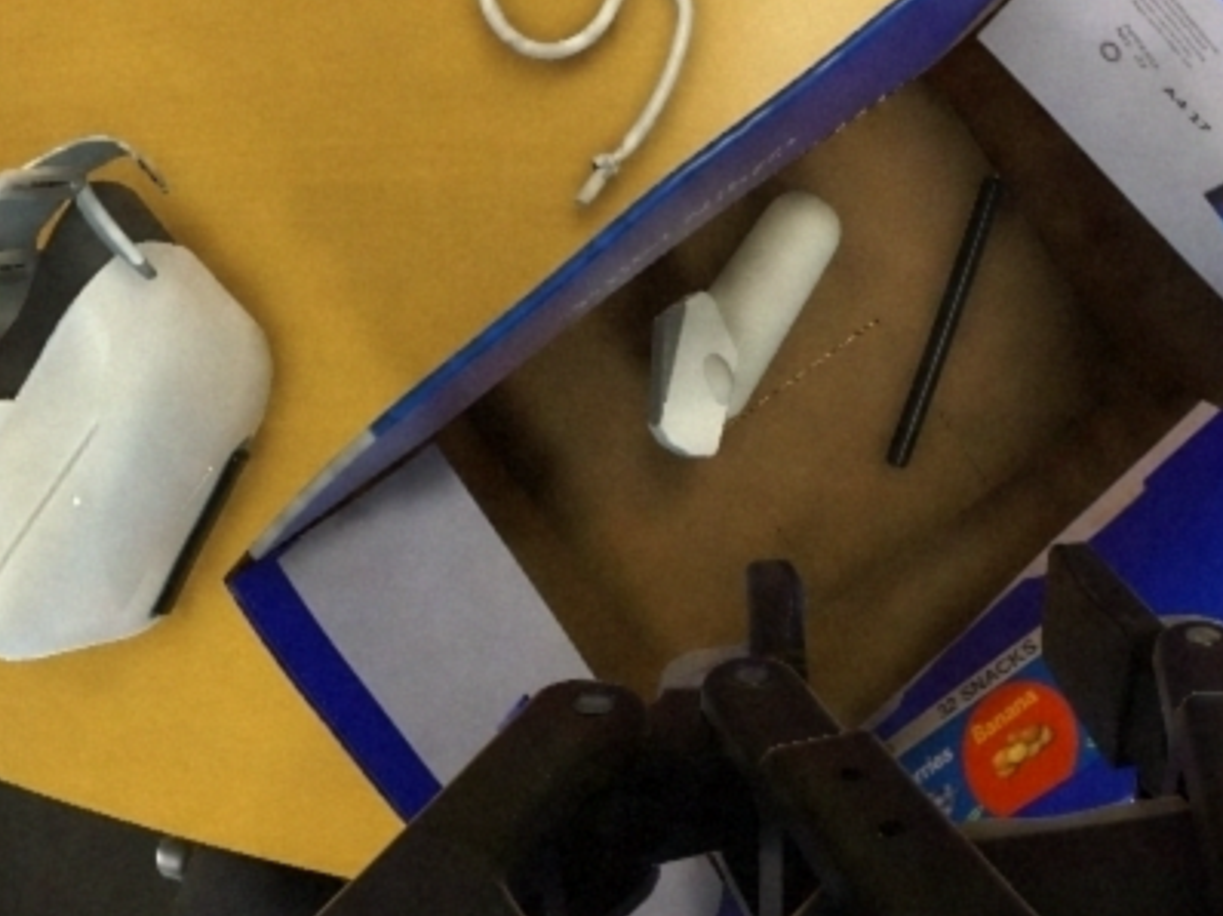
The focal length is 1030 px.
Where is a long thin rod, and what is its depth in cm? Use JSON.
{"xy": [947, 327], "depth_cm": 39.9}
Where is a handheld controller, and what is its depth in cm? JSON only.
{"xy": [782, 256], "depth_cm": 37.5}
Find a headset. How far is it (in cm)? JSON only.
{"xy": [56, 422], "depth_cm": 31.5}
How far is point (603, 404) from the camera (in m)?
0.41
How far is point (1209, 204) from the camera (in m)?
0.22
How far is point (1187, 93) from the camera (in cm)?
20.3
